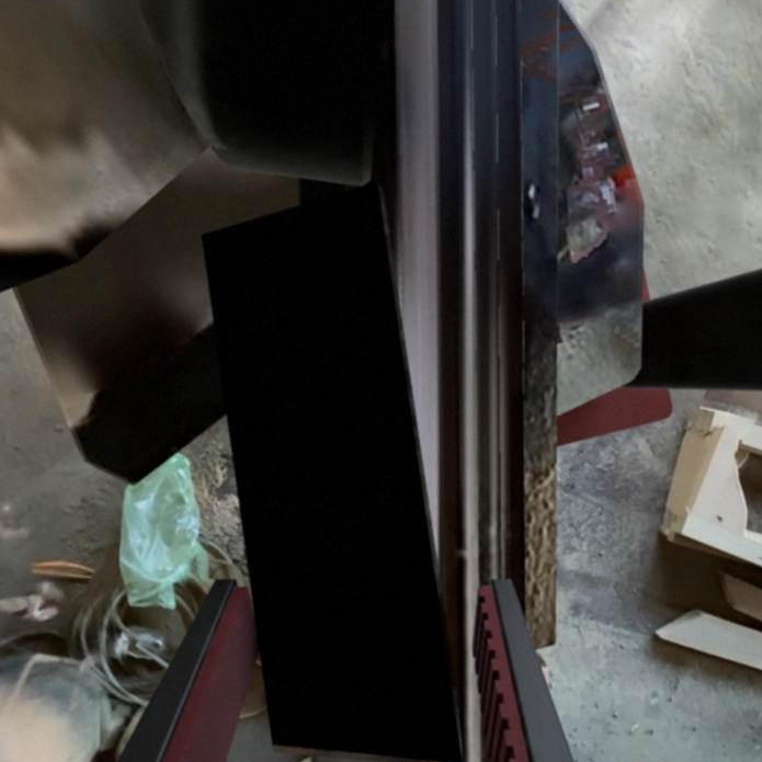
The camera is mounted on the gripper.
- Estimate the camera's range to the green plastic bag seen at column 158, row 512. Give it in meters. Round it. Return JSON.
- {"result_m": 1.08}
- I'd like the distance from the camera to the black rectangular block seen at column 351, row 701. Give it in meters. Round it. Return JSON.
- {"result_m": 0.10}
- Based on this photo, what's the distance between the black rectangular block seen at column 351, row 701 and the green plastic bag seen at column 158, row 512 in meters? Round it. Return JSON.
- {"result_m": 1.16}
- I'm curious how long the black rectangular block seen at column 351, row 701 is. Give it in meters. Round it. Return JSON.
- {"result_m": 0.12}
